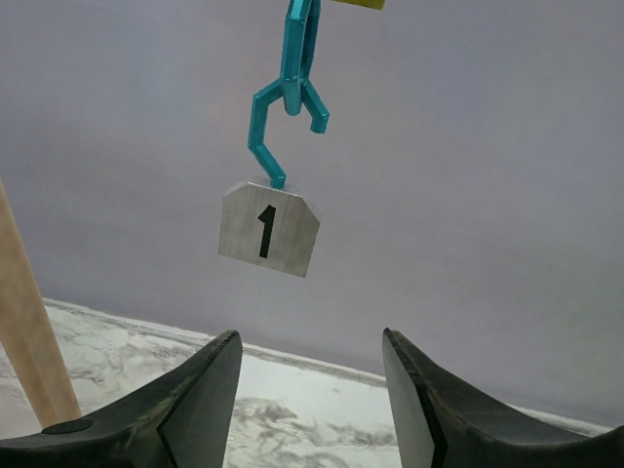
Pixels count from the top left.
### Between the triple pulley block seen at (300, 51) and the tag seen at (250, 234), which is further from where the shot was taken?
tag

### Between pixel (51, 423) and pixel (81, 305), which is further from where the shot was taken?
pixel (81, 305)

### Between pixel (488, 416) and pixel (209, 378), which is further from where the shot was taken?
pixel (209, 378)

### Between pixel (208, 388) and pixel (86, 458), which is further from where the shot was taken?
pixel (208, 388)

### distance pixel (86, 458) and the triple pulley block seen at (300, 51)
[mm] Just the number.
89

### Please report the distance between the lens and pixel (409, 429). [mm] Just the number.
102

